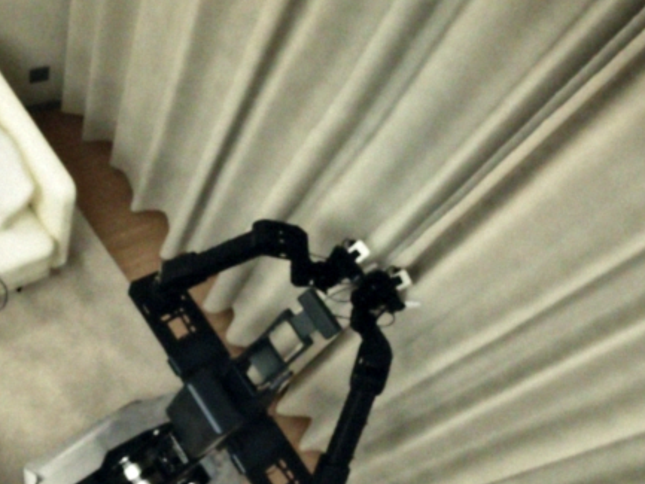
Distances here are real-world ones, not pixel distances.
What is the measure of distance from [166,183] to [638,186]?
6.664 ft

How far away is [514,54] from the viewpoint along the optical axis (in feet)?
4.089

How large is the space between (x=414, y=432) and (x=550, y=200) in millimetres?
965

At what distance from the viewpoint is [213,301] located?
2.563 meters

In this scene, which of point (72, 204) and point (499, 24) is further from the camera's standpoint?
point (72, 204)

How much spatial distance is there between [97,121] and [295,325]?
2034 mm

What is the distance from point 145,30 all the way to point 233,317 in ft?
4.222

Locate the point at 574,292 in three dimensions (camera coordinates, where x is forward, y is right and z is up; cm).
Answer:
(124.3, 56.2, -11.3)

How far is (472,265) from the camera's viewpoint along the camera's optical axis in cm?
146.6

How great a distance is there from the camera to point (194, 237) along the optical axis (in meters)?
2.658

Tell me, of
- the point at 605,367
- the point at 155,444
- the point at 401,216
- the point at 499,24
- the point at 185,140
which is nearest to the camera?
the point at 499,24

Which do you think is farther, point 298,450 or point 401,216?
point 298,450

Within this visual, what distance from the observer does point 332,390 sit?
7.486 ft

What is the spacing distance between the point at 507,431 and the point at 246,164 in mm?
1273

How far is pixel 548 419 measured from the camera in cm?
152.4

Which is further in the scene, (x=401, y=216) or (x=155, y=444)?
(x=155, y=444)

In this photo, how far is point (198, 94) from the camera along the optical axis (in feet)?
7.190

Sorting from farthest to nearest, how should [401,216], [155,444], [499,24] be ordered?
[155,444] → [401,216] → [499,24]

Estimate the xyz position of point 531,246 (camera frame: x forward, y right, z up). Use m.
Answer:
(1.358, 0.507, -0.011)

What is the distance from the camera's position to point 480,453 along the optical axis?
1.739m

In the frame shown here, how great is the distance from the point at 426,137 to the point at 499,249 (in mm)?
344

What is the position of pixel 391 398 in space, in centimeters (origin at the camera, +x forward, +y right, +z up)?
(186.6, 22.7, -51.5)

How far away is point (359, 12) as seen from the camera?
5.130 feet
